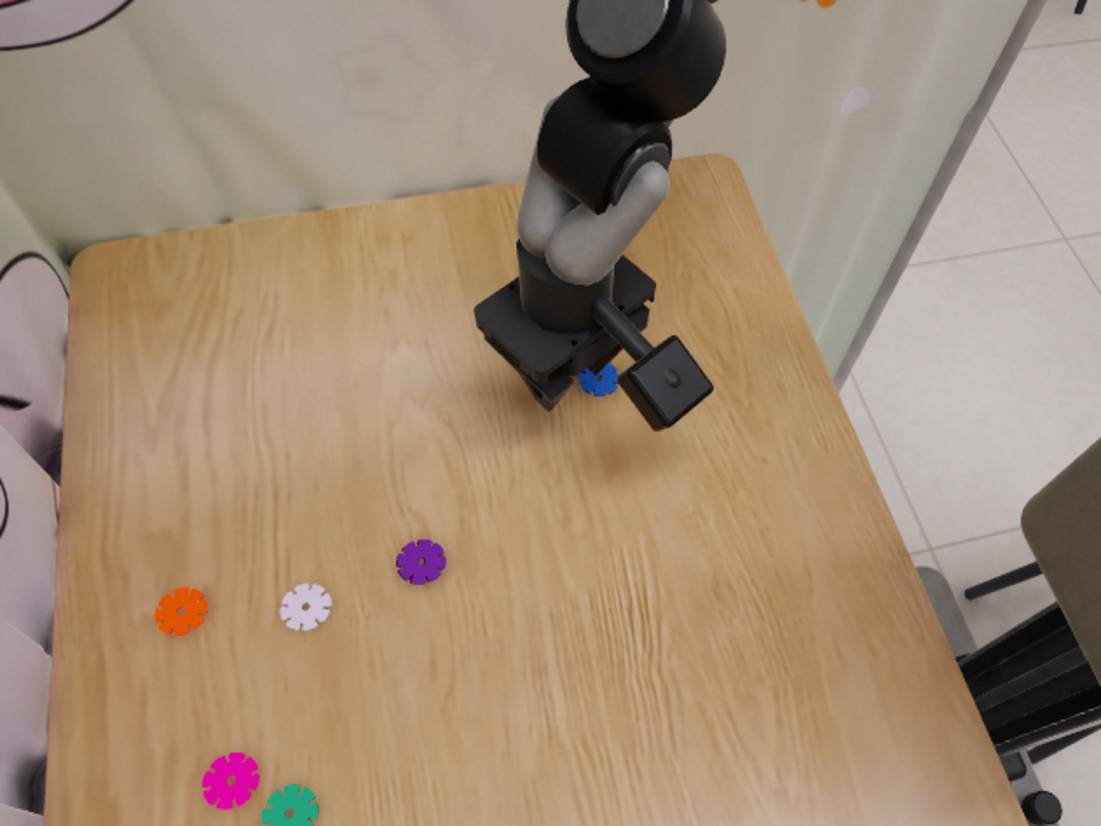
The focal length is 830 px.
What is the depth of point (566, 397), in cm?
65.0
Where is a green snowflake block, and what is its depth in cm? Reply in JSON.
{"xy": [307, 795], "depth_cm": 50.5}
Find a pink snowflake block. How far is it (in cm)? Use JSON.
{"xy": [224, 774], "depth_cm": 50.7}
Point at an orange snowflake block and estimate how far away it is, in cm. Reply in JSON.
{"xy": [192, 599], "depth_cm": 55.4}
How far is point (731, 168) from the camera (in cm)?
77.8
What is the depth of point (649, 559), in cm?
59.4
